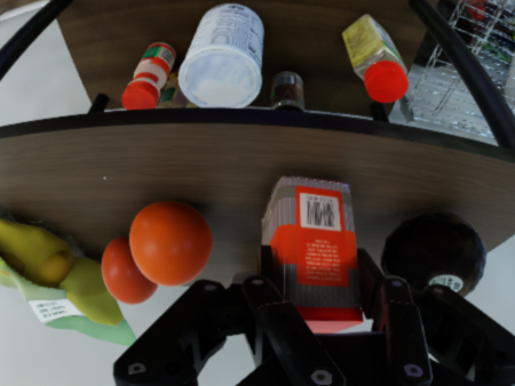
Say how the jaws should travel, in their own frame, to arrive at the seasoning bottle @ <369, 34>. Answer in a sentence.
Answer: Head 115 millimeters to the right, 204 millimeters up and 266 millimeters forward.
